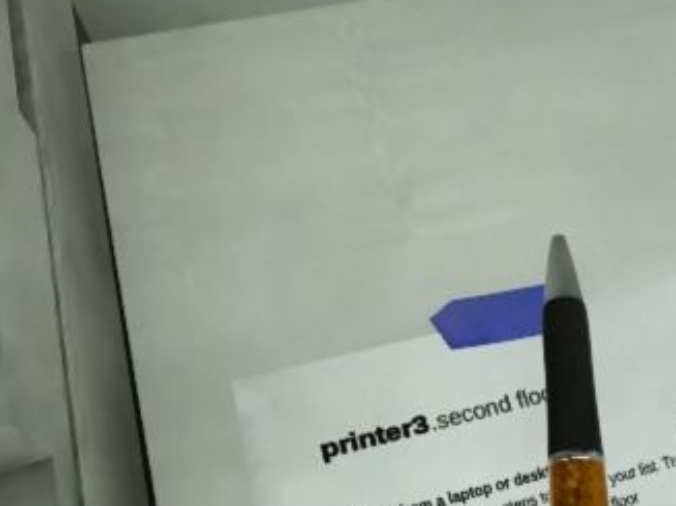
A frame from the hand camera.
Q1. Quick one: depth of the spot at x=118, y=50? [cm] Number only.
A1. 38.1

Q2. is the pen at x=571, y=478 more distant from the lens than the spot at x=395, y=502
A2. No

Q3. Estimate the camera's range to the spot at x=387, y=277. [cm] Number only.
A3. 32.2

Q4. In the actual world, the spot at x=387, y=277 is how far from the pen at x=571, y=478? [cm] Number only.
A4. 17.6

